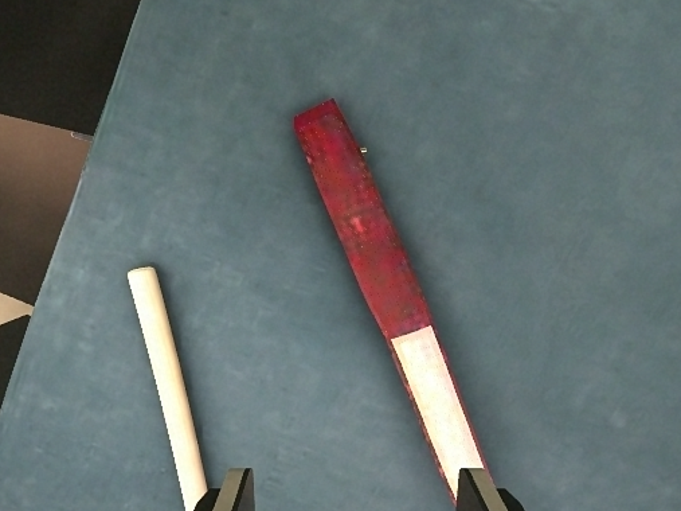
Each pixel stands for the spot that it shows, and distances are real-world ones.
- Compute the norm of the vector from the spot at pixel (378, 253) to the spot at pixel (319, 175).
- About 2.2 inches.
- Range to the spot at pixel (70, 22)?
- It's roughly 10.1 inches from the lens.
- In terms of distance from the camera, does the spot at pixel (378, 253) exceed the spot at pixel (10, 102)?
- no
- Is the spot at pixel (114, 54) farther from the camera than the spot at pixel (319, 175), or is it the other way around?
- That would be the spot at pixel (114, 54).
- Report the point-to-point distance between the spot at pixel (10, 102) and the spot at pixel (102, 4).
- The distance is about 4.1 inches.
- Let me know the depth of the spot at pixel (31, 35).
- I'd say 9.2 inches.
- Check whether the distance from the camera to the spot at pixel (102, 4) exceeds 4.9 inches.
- yes
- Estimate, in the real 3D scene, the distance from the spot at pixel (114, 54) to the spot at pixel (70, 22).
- Estimated: 2.2 inches.
